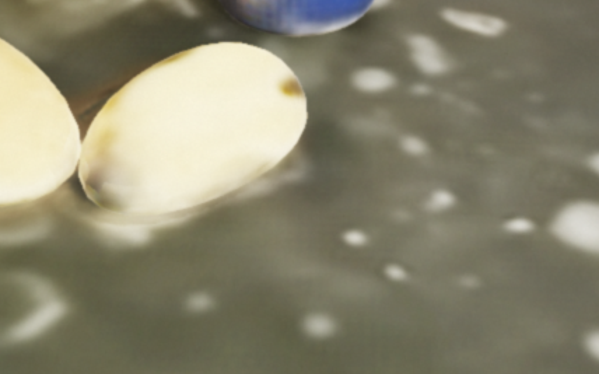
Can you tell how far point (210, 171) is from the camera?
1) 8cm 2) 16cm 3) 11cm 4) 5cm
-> 2
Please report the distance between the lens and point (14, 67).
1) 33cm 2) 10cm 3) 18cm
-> 3
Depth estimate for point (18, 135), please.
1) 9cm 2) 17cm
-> 2
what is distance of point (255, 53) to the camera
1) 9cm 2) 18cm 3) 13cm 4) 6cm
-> 2
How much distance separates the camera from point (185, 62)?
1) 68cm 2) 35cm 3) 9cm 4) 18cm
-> 4
